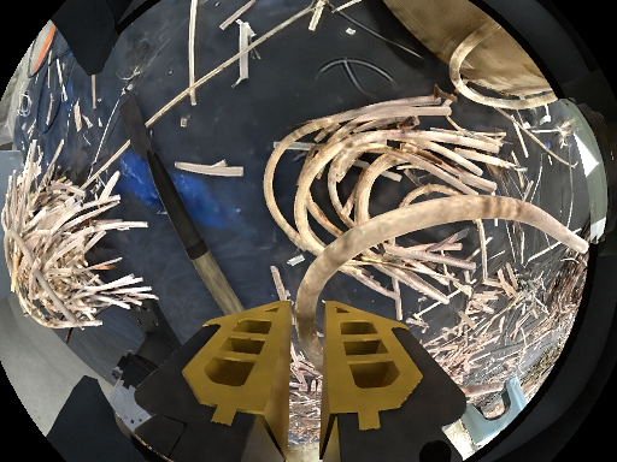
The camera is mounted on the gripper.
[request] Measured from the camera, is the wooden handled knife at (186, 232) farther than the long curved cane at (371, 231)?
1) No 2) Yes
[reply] 2
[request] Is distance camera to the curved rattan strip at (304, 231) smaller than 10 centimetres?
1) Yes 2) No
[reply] 2
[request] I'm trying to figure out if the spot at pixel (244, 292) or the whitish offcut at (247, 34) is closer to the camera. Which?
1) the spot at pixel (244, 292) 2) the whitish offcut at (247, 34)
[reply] 2
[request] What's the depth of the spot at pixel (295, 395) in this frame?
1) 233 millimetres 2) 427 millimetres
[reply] 2
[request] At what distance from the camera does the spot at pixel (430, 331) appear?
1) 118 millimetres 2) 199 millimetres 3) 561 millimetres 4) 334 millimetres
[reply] 4
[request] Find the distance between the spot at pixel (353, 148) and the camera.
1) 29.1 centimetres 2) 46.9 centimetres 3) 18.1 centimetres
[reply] 3
